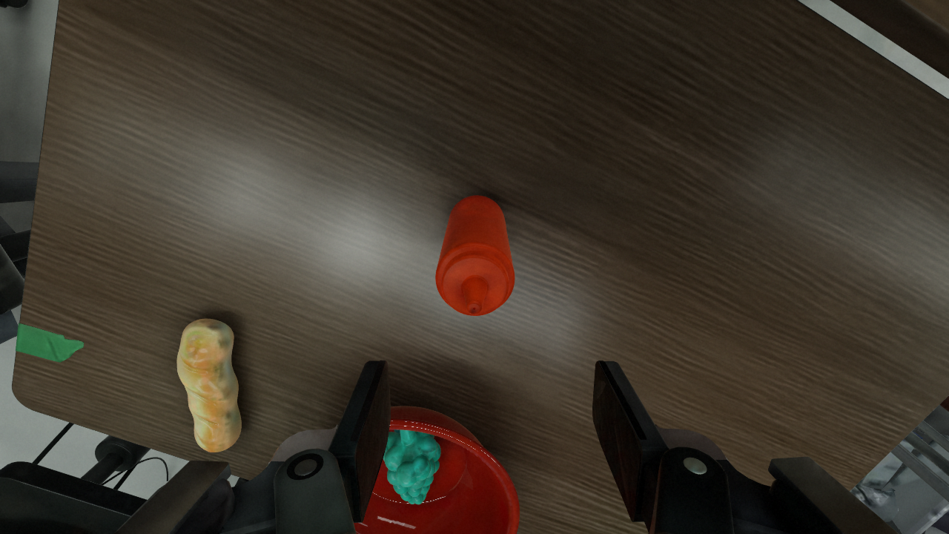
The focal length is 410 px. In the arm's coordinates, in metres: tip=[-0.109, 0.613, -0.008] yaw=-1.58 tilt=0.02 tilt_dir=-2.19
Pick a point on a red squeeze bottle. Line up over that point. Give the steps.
Red squeeze bottle: pixel (483, 273)
Where the gripper would land: (484, 314)
Offset right in the image ≈ -0.001 m
Offset up in the image ≈ 0.020 m
Image right, in the arm's axes = (cos(yaw), sin(yaw)) = (cos(-1.58), sin(-1.58)) = (-0.009, -1.000)
Image up, in the arm's axes = (-sin(yaw), cos(yaw)) = (1.000, -0.009)
Move = offset right × image right + offset up × image up = -0.001 × (-0.009, -1.000) + 0.020 × (1.000, -0.009) = (0.020, 0.001) m
Target = tip + move = (-0.109, 0.613) + (0.020, 0.001) = (-0.089, 0.614) m
Length of the move = √(0.020² + 0.001²) = 0.02002 m
Lined up before the move (within 0.02 m)? 0.02002 ≥ 0.02, so no
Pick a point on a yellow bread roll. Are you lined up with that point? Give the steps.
Yellow bread roll: pixel (195, 354)
Where the gripper would land: (484, 314)
Offset right in the image ≈ -0.179 m
Offset up in the image ≈ -0.060 m
Image right, in the arm's axes = (cos(yaw), sin(yaw)) = (cos(-1.58), sin(-1.58)) = (-0.009, -1.000)
Image up, in the arm's axes = (-sin(yaw), cos(yaw)) = (1.000, -0.009)
Move = offset right × image right + offset up × image up = -0.179 × (-0.009, -1.000) + (-0.060) × (1.000, -0.009) = (-0.058, 0.180) m
Target = tip + move = (-0.109, 0.613) + (-0.058, 0.180) = (-0.167, 0.793) m
Length of the move = √((-0.058)² + 0.180²) = 0.189 m
Lined up (within 0.02 m)? 0.189 ≥ 0.02, so no
